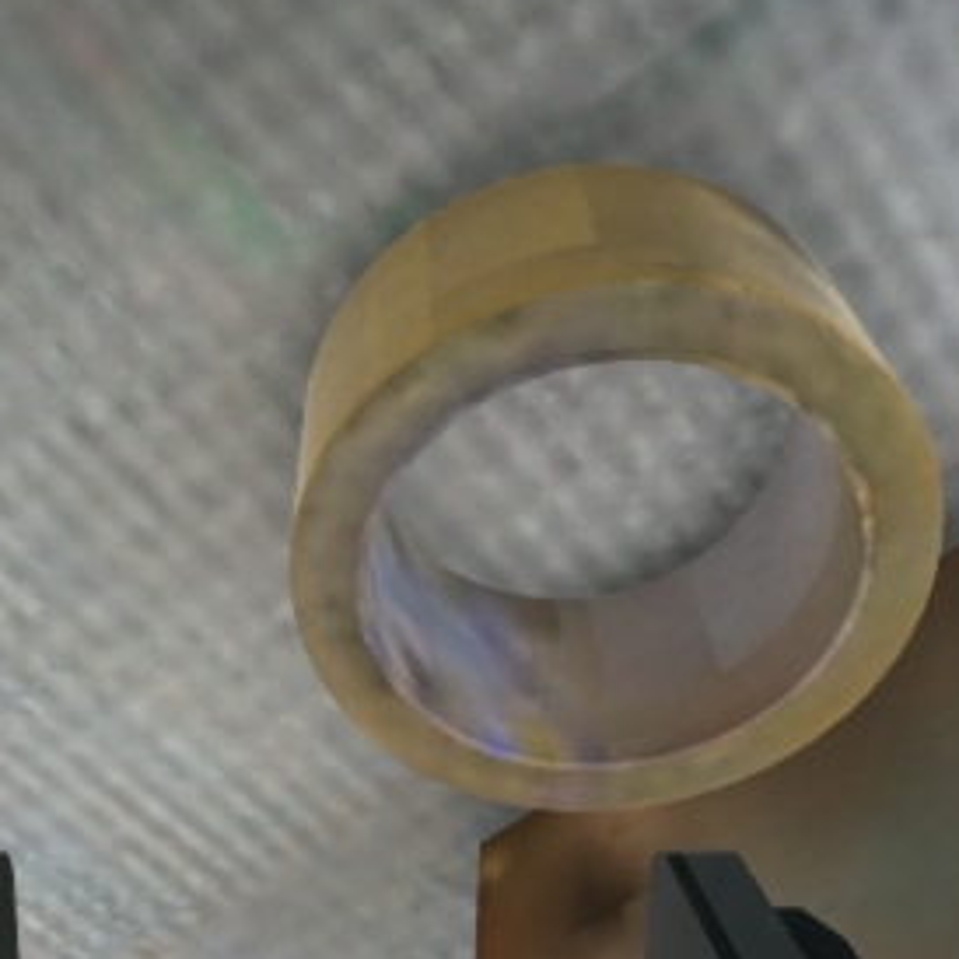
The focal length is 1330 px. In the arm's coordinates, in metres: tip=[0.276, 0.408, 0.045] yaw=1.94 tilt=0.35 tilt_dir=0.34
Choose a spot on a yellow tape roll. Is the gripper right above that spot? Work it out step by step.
Yellow tape roll: pixel (841, 484)
Where the gripper would land: (338, 461)
Error right in the picture ≈ 0.078 m
Error up in the picture ≈ -0.011 m
Picture right, in the arm's axes = (cos(yaw), sin(yaw)) = (cos(1.94), sin(1.94)) = (-0.361, 0.933)
Picture up, in the arm's axes = (-sin(yaw), cos(yaw)) = (-0.933, -0.361)
Move = error right * picture right + error up * picture up = 0.078 * (-0.361, 0.933) + (-0.011) * (-0.933, -0.361) = (-0.018, 0.077) m
Target = tip + move = (0.276, 0.408) + (-0.018, 0.077) = (0.258, 0.485) m
Length of the move = sqrt((-0.018)^2 + 0.077^2) = 0.079 m
Lined up (within 0.02 m)? 0.079 >= 0.02, so no
